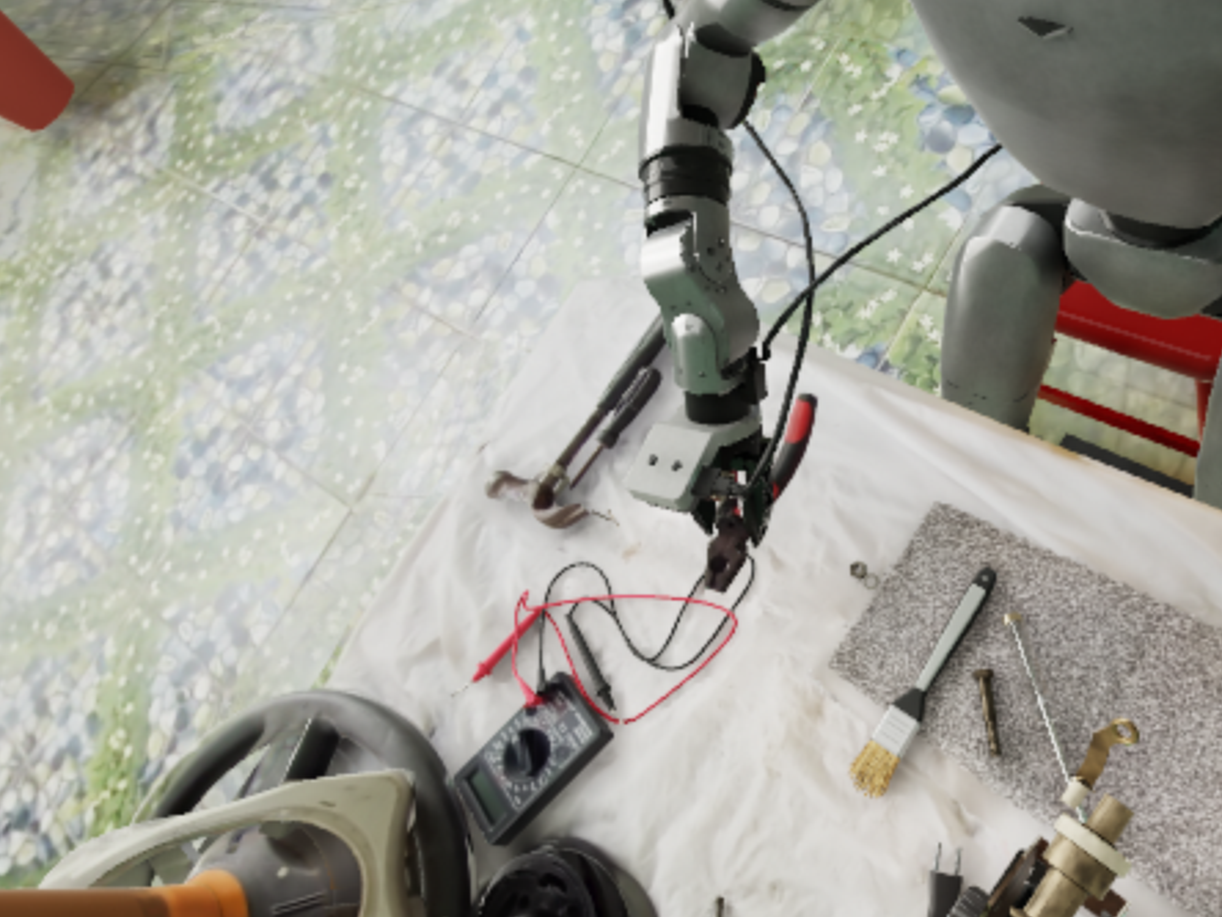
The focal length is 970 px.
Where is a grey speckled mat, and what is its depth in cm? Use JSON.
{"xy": [1102, 645], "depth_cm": 67.4}
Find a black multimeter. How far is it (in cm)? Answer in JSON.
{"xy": [507, 766], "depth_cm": 80.2}
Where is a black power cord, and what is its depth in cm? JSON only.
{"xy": [942, 882], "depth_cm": 64.3}
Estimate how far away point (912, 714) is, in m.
0.699
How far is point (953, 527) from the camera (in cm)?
75.1
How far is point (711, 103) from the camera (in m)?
0.665
